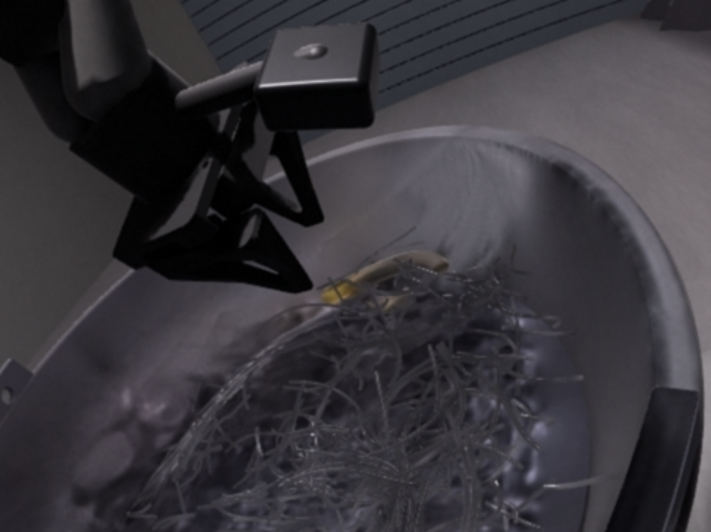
Operator: Please tell me the depth of the spot at x=475, y=271 as seen from the camera.
A: 0.140 m
B: 0.301 m
C: 0.650 m
Robot: B
Operator: how far away is the spot at x=2, y=16 from the camera in this shot
A: 0.166 m
B: 0.247 m
C: 0.111 m
Robot: A
Operator: Report the depth value at the spot at x=138, y=359.
A: 0.774 m
B: 0.370 m
Robot: B
Operator: what is distance of the spot at x=323, y=318 to the camera
A: 0.175 m
B: 0.375 m
Robot: B
Operator: Is distance camera to the spot at x=676, y=339 smaller than 0.28 m?
A: Yes
B: No
Robot: A
Operator: What's the camera's distance to the spot at x=110, y=292?
A: 0.661 m
B: 0.369 m
C: 0.206 m
D: 0.115 m
Robot: B
Operator: From where this photo was taken, how far away is the spot at x=622, y=431?
A: 0.135 m
B: 0.074 m
Robot: A
